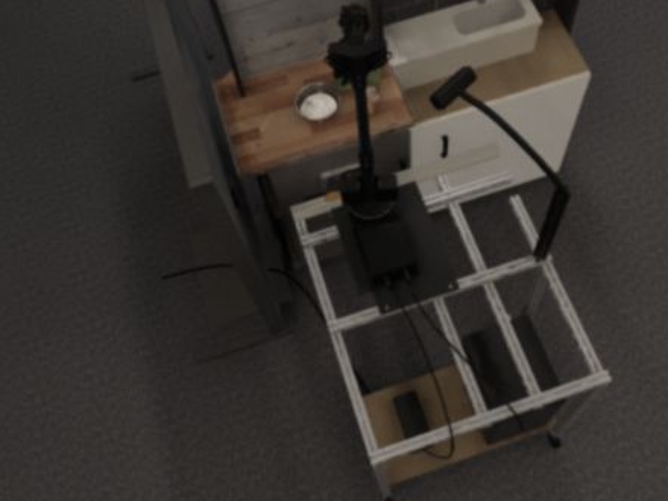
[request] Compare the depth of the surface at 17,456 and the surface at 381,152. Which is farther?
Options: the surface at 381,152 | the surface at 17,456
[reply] the surface at 17,456
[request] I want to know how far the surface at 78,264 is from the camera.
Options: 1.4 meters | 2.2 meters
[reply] 2.2 meters
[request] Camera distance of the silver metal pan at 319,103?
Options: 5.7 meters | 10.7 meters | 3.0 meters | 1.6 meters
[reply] 1.6 meters
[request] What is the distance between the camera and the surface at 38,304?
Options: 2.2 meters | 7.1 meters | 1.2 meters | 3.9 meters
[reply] 2.2 meters
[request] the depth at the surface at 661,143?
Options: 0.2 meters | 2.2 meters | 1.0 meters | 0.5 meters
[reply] 2.2 meters
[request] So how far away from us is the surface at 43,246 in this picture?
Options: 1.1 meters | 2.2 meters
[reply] 2.2 meters
